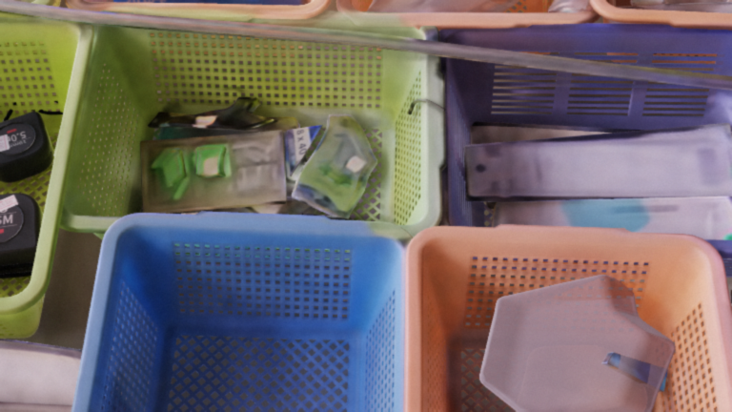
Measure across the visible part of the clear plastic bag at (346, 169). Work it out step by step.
Physical size: about 6.7 cm
Edges: (313, 152), (367, 180)
Size in pixels = sqrt((367 - 313)^2 + (180 - 152)^2) = 61 px
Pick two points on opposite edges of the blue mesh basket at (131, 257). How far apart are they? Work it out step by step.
Physical size: about 27.6 cm
Edges: (89, 311), (405, 311)
Size in pixels = 405 - 89 = 316 px
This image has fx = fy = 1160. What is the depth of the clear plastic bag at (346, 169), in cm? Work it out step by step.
Depth = focal length * physical size / size in pixels = 1160 * 6.7 / 61 = 127.4 cm
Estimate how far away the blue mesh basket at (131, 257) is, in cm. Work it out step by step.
Depth = focal length * physical size / size in pixels = 1160 * 27.6 / 316 = 101.3 cm
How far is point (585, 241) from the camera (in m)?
1.06
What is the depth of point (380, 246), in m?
1.07
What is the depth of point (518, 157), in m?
1.22
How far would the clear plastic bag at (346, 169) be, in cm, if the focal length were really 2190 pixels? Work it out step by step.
Depth = focal length * physical size / size in pixels = 2190 * 6.7 / 61 = 240.5 cm
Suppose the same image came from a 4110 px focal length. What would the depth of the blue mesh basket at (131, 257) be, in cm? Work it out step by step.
Depth = focal length * physical size / size in pixels = 4110 * 27.6 / 316 = 359.0 cm
